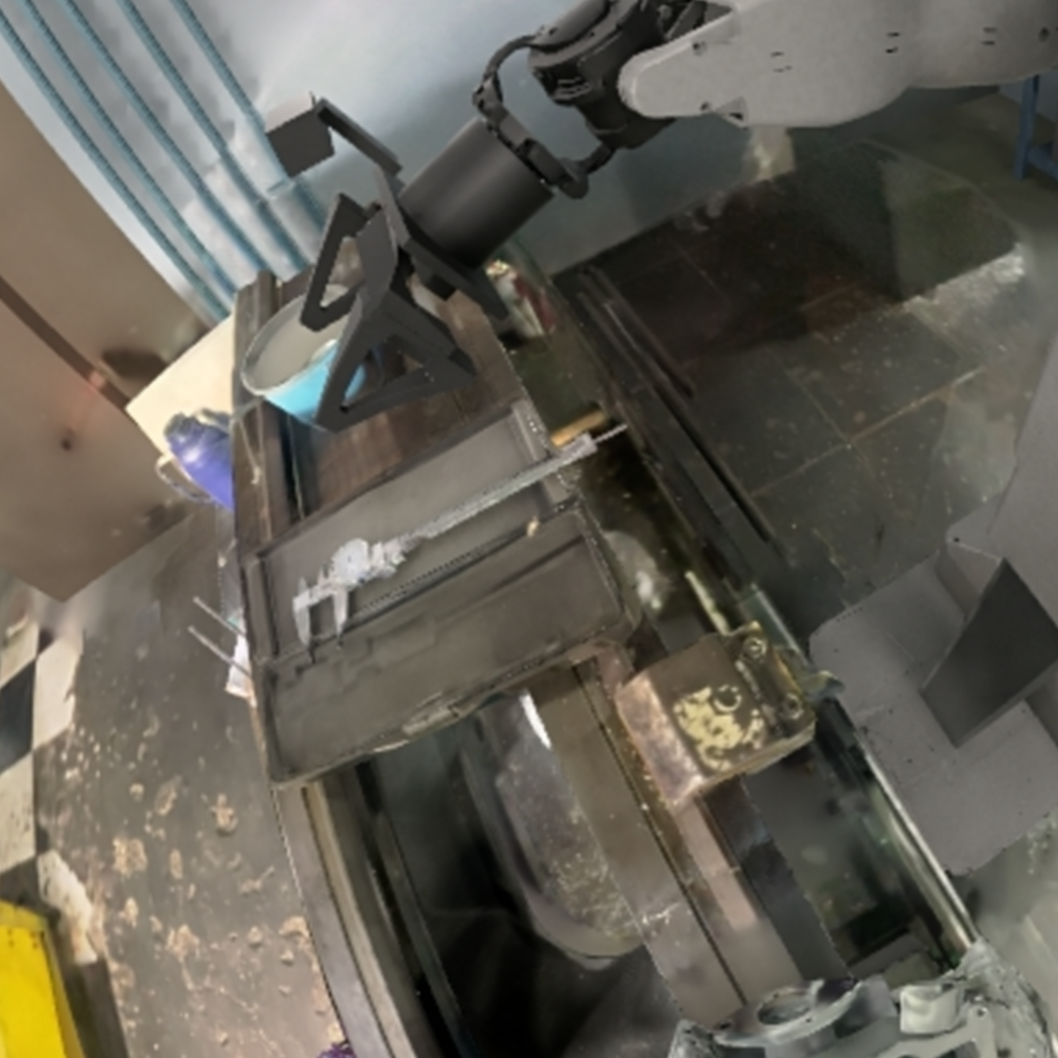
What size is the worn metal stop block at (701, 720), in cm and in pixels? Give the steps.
Actual size ~ 10.2 cm
Endpoints: (641, 754), (788, 671)
Apparent size = sqrt((788 - 641)**2 + (754 - 671)**2) = 169 px
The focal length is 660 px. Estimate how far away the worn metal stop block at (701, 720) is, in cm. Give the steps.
Distance = focal length * actual size / apparent size = 660 * 10.2 / 169 = 39.8 cm
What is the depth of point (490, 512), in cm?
49.9
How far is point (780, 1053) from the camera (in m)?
0.233
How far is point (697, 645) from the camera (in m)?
0.389
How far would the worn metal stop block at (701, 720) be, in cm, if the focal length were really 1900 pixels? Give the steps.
Distance = focal length * actual size / apparent size = 1900 * 10.2 / 169 = 114.7 cm
